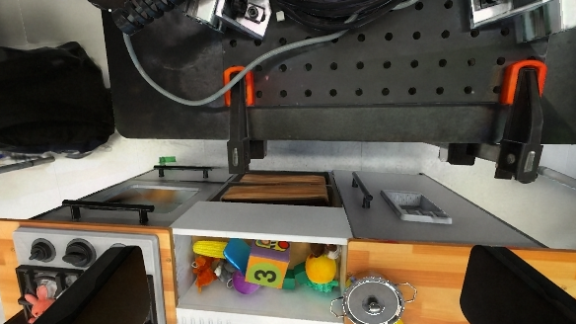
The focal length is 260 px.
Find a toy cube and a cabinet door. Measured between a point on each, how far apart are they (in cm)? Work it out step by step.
Toy cube: pixel (263, 255), depth ≈ 48.8 cm
Cabinet door: pixel (378, 217), depth ≈ 55.3 cm
Difference in the image plane ≈ 24.3 cm
Depth difference = 55.3 - 48.8 = 6.5 cm
Total distance = sqrt(difference in the image plane^2 + depth difference^2) = sqrt(24.3^2 + 6.5^2) = 25.2 cm
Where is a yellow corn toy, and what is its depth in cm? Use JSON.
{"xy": [210, 247], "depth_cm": 55.6}
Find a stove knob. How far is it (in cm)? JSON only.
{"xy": [72, 253], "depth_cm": 48.3}
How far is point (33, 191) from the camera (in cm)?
118.6
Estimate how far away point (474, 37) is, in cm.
24.5
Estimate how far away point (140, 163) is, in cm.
109.9
